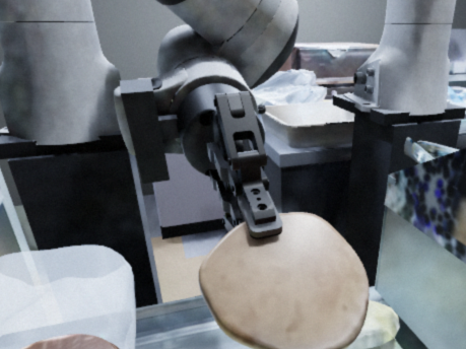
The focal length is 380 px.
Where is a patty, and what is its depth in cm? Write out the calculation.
Location: (292, 288)
Edge pixels: (209, 309), (365, 270)
Span in the image = √((365 - 209)² + (309 - 270)²) = 161 px
True span ≈ 10.0 cm
Depth = focal length · true span / span in the image = 380 · 10.0 / 161 = 23.6 cm
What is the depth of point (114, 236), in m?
0.561
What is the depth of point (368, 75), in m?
0.687
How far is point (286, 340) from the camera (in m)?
0.213
